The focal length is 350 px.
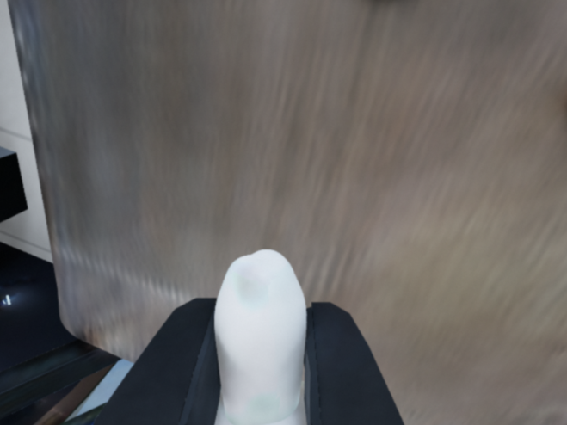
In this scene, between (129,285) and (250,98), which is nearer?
(250,98)

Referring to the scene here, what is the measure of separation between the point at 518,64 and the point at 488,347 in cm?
12.8

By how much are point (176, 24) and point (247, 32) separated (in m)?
0.031

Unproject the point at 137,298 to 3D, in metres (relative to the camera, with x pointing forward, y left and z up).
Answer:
(0.233, 0.095, -0.056)

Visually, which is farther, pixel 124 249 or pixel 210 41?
pixel 124 249

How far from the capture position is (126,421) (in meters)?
0.068

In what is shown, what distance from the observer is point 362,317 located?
18.1 centimetres

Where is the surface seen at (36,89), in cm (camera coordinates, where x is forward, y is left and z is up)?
(17.7, 12.4, 6.2)

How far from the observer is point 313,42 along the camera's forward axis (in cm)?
12.6

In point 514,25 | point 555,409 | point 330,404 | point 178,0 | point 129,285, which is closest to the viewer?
point 330,404

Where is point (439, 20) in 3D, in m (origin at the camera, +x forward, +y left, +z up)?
(0.111, -0.052, 0.064)

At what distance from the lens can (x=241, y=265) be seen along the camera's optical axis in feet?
0.285

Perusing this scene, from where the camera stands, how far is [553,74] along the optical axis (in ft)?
0.356

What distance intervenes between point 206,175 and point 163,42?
6.0 centimetres

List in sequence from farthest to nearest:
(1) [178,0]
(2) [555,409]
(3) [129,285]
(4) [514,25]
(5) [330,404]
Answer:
(3) [129,285]
(2) [555,409]
(1) [178,0]
(4) [514,25]
(5) [330,404]

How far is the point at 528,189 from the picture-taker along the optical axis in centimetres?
12.7

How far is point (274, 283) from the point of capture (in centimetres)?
8.3

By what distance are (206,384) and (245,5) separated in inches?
4.94

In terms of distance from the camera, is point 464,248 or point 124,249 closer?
point 464,248

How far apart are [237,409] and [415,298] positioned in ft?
0.345

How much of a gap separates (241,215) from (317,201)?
0.134 feet

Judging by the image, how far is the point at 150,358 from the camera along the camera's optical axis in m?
0.081

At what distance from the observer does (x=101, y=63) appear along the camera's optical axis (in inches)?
6.23
